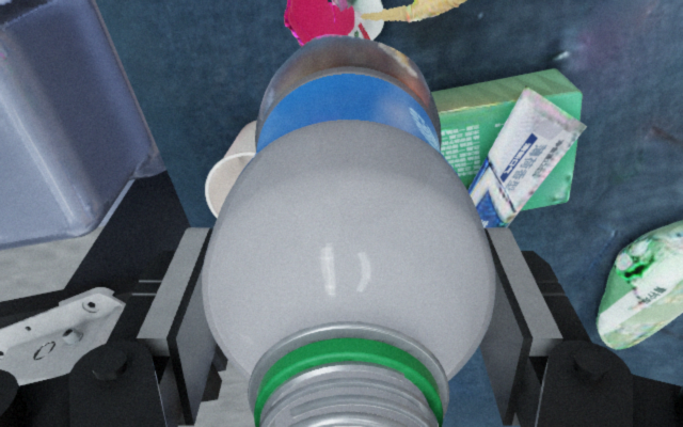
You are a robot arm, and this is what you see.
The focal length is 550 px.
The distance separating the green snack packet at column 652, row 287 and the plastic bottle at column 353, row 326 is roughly 20.3 inches.
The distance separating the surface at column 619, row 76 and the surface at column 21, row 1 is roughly 20.0 inches.
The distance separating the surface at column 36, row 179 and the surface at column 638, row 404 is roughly 19.7 inches.
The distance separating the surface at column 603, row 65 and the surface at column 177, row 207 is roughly 19.8 inches.
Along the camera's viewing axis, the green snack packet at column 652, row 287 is 20.0 inches out.
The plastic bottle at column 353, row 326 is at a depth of 3.2 inches.
